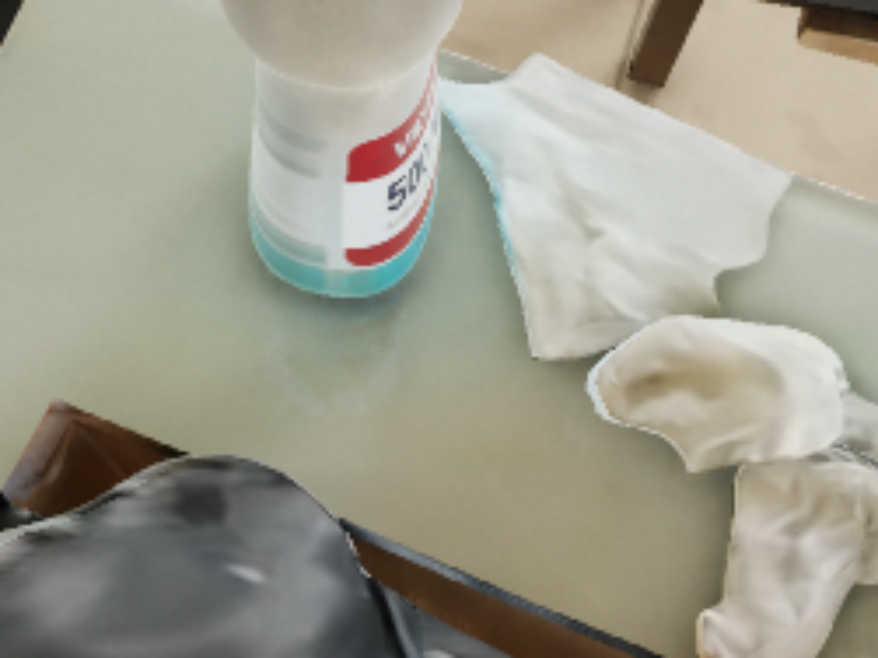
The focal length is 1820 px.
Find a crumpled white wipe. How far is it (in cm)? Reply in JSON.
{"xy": [753, 379], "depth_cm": 56.0}
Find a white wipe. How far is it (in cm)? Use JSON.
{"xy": [617, 194], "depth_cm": 59.9}
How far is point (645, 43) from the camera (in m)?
1.433
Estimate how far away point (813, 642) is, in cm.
54.4
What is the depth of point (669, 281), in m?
0.592
